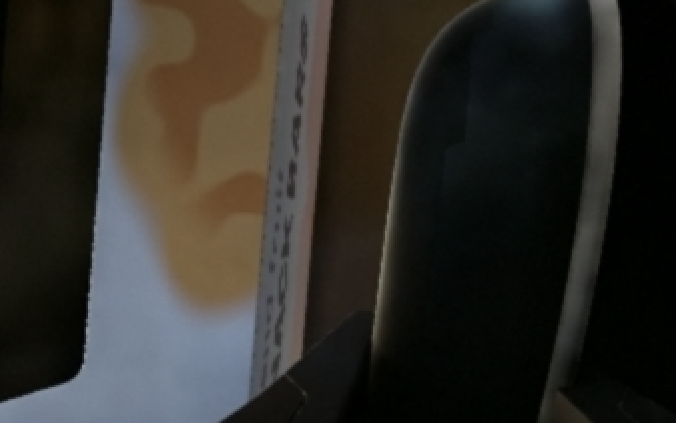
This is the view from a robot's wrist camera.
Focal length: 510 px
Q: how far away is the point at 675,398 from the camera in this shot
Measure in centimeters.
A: Looks like 10.9 centimeters.
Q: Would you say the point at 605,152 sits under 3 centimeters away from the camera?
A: No.
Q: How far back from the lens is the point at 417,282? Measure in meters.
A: Roughly 0.076 meters.
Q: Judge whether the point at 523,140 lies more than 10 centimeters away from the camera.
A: No.
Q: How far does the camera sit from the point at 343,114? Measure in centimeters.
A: 20.3 centimeters from the camera.
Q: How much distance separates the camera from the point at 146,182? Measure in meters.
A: Depth: 0.100 meters.
